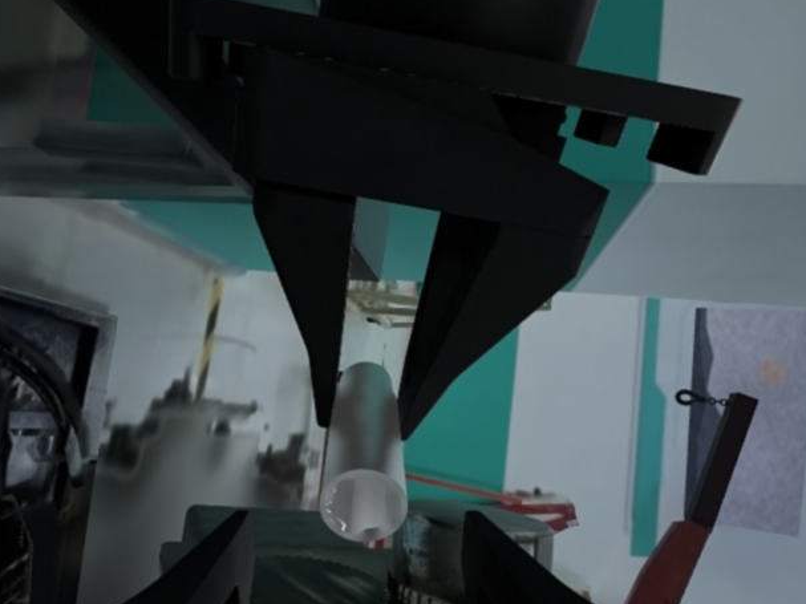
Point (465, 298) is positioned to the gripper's right.
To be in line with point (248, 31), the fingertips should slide 2 centimeters to the left.
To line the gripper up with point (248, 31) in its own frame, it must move 10 centimeters up.
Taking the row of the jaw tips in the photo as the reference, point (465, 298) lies above it.
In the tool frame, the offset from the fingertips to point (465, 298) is 2 centimeters to the right, 5 centimeters up and 2 centimeters forward.
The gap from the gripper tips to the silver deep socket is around 3 centimeters.
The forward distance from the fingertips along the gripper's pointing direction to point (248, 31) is 1 centimeter.
